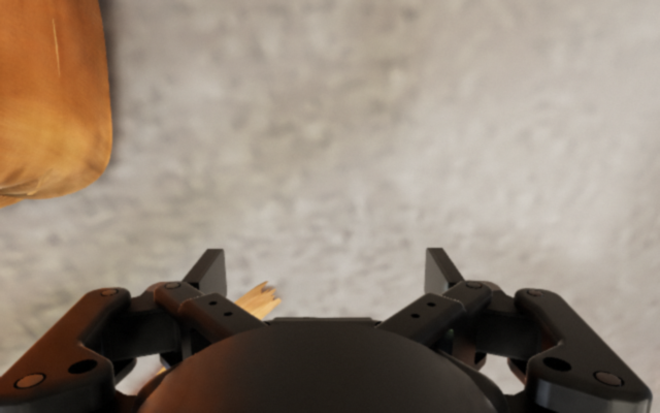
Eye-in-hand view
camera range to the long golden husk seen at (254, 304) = 0.35 meters
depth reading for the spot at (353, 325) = 0.08 meters
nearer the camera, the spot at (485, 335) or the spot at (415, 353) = the spot at (415, 353)
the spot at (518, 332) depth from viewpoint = 0.14 meters
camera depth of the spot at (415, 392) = 0.06 meters
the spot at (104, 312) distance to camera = 0.13 meters
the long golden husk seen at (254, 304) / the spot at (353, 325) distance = 0.29 meters
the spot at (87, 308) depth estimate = 0.13 meters
